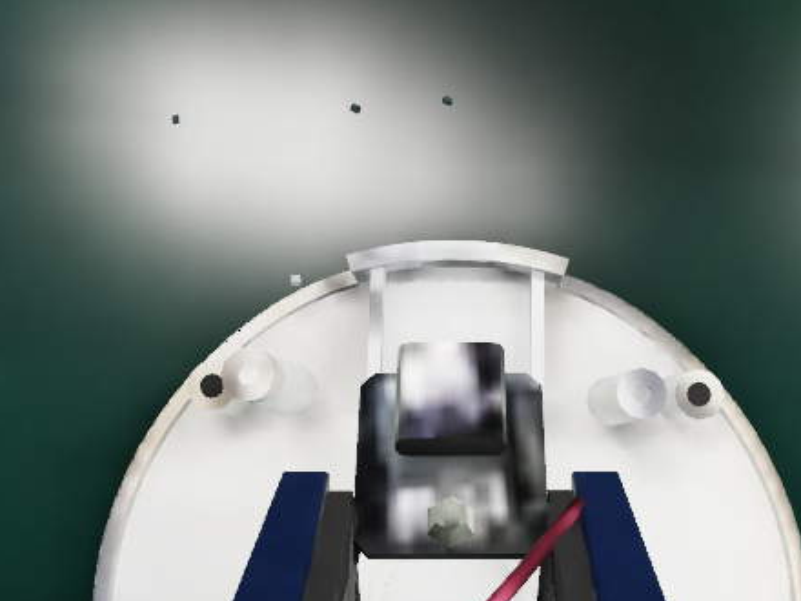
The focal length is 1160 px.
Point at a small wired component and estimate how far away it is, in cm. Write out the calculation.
Position in the image: (426, 448)
Endpoints: (357, 526), (571, 526)
Size in the image = 571 - 357 = 214 px
Physical size ≈ 1.6 cm
Depth = focal length · physical size / size in the image = 1160 · 1.6 / 214 = 8.7 cm
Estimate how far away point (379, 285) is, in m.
0.13
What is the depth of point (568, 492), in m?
0.09
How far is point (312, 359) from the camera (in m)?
0.14
